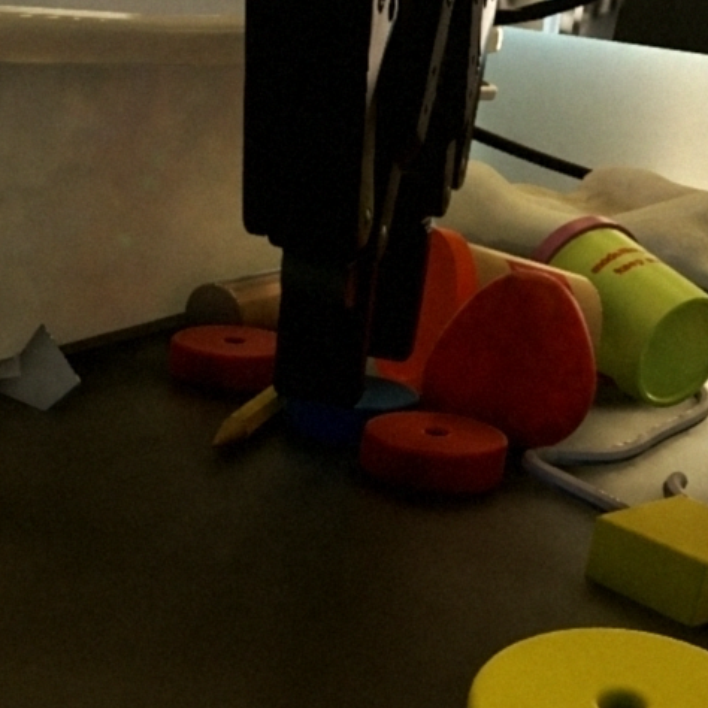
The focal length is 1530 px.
> Distance between the red rounded toy located at (475, 366) and the small yellow block located at (683, 580) please
I need it in inches. Digits only.
4.0
> Please tell me the depth of the small yellow block located at (683, 580) as seen from the camera. I need it in inches. Digits only.
12.0
> Given the surface at (590, 205) and the red rounded toy located at (475, 366), return the one closer to the camera.
red rounded toy located at (475, 366)
> Estimate the real-world distance between the surface at (592, 78) and the surface at (520, 602). I need it in inches. Digits only.
70.5
